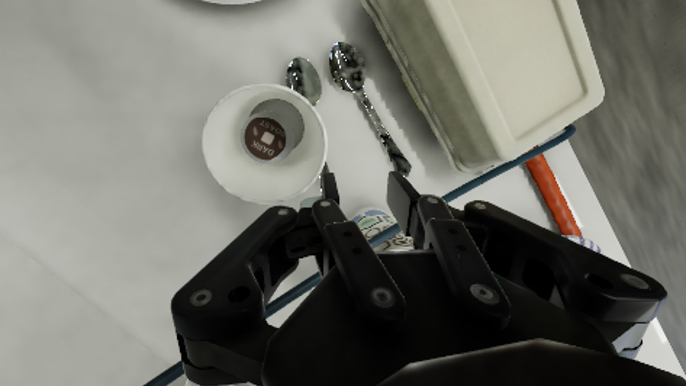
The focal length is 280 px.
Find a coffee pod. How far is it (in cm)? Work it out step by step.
Pixel: (269, 128)
Edges: (241, 137), (294, 137)
Size in pixels = 294 − 241 = 53 px
True size ≈ 4.9 cm
Distance from the camera = focal length × true size ÷ size in pixels = 280 × 4.9 ÷ 53 = 25.9 cm
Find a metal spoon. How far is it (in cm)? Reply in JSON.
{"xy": [350, 63], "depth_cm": 29.4}
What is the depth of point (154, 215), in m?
0.326
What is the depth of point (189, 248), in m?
0.340
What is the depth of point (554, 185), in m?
0.343
